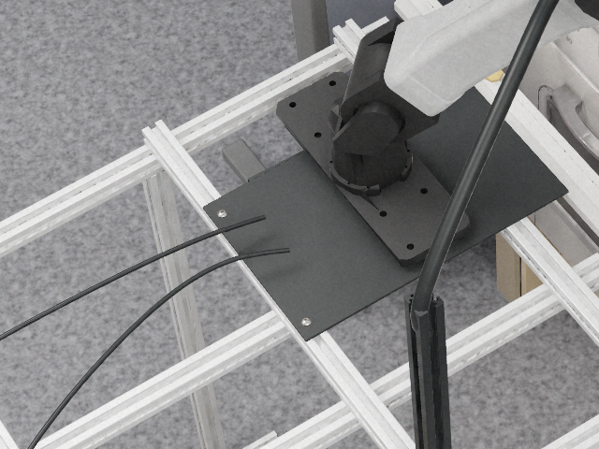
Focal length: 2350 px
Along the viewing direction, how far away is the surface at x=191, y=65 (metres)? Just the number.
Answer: 2.89
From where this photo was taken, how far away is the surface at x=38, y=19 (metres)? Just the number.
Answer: 2.95
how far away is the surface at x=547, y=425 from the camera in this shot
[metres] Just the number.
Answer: 2.55
